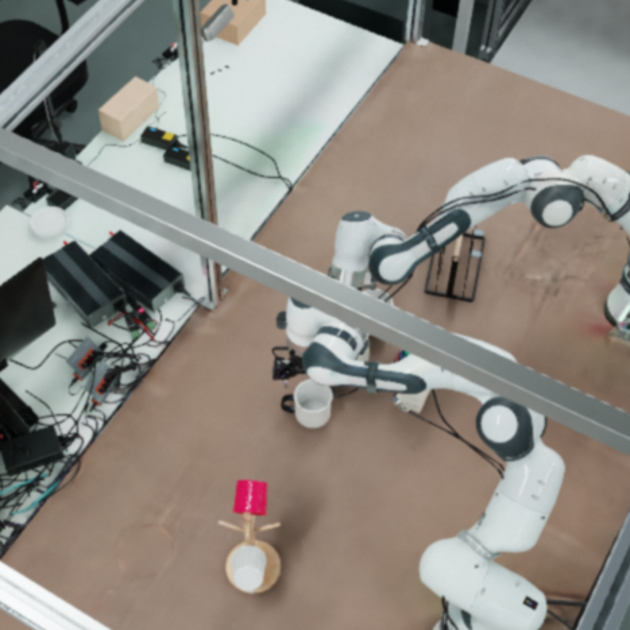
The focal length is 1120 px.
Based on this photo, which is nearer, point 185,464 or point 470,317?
point 185,464

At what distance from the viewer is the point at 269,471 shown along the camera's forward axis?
2736mm

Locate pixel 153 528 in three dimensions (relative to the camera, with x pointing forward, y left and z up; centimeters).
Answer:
(264.6, 38.1, -50.1)

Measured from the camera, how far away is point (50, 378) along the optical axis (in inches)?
113.88

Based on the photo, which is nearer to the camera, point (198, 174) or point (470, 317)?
point (198, 174)

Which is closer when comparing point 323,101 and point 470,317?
point 470,317

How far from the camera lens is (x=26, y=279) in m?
2.58

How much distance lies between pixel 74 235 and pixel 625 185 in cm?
150.5

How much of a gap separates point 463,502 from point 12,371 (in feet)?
3.92

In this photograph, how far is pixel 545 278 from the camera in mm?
3088

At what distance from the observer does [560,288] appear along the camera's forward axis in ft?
10.07

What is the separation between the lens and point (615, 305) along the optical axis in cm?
297.8

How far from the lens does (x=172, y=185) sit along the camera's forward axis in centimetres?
328.3

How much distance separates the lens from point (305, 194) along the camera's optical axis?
10.673 ft

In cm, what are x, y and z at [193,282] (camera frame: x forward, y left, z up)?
(307.8, 33.3, 8.9)

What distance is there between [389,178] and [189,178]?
58.7 cm

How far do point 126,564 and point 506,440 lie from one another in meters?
0.99
